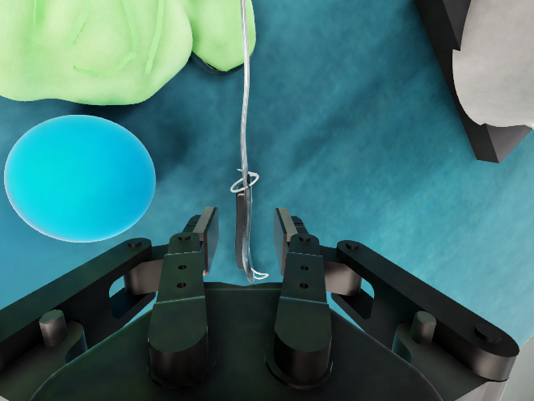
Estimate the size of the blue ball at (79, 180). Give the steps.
Actual size: about 5.7 cm
Edges: (79, 115), (79, 242)
Apparent size = 242 - 115 = 127 px
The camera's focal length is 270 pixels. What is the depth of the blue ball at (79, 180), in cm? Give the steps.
Distance = focal length * actual size / apparent size = 270 * 5.7 / 127 = 12.1 cm
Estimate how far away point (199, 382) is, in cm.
5.4
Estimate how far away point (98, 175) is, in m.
0.110
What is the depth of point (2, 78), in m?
0.106
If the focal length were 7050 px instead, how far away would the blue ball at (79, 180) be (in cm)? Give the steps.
Distance = focal length * actual size / apparent size = 7050 * 5.7 / 127 = 316.4 cm
